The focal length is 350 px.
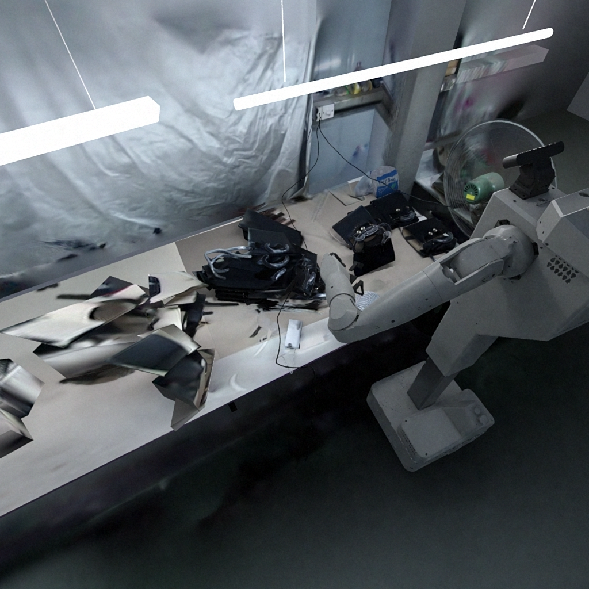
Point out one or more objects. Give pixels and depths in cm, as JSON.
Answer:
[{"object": "black handbag", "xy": [367, 251], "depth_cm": 194.0}, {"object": "white power bank", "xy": [290, 344], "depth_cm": 169.6}]

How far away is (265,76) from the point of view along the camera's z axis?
1.817 meters

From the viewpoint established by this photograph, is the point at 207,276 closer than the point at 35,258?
Yes

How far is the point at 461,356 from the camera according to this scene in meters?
1.440

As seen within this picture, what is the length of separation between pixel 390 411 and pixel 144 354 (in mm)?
1385

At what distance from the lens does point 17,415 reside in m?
1.494

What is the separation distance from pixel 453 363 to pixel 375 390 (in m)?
0.690

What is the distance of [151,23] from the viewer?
1.459 metres

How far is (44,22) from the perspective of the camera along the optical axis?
131.8 cm

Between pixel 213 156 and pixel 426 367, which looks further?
pixel 213 156

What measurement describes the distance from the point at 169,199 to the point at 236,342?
996 millimetres

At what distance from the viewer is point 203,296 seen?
189.9 centimetres

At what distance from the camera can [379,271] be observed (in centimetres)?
200.5

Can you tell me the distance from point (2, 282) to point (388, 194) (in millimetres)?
2392

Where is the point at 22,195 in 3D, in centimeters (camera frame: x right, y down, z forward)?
(-133.5, -48.6, 169.4)

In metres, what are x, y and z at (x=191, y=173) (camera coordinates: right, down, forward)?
(-0.603, -0.707, 2.029)

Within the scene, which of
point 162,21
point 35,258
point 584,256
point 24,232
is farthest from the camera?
point 35,258

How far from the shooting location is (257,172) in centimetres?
222.3
